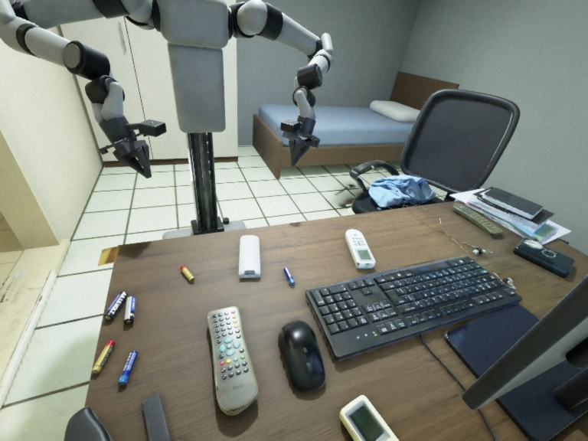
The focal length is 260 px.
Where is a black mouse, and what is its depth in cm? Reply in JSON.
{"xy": [296, 344], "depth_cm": 40.3}
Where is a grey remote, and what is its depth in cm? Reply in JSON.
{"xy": [228, 351], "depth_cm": 39.4}
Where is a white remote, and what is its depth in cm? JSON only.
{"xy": [353, 239], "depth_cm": 66.5}
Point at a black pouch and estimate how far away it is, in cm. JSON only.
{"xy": [563, 269], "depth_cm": 65.7}
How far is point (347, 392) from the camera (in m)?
0.39
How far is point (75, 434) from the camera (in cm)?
29.2
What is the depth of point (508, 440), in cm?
36.2
